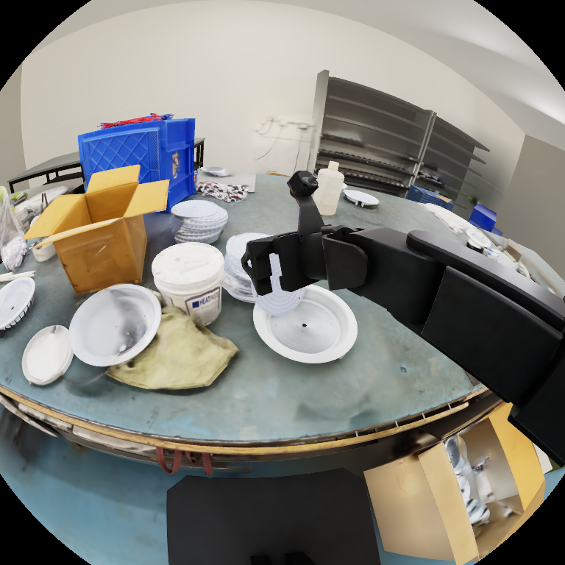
Question: i need the depth for the white round led housing at (321, 321)
Answer in centimeters.
Answer: 39.1 cm.

Question: Would the point at (403, 310) be farther from the viewpoint than the open cardboard box at (104, 218)? Write 1 for yes and 0 for no.
Answer: 0

Question: Estimate the real-world distance between the led disc at (193, 210) and the open cardboard box at (104, 218). Answer in centimeters.
Answer: 24.6 cm.

Question: What is the Euclidean distance between the white bucket lid at (42, 352) and the white round led housing at (321, 321) (centimeters)?
Answer: 49.3 cm.

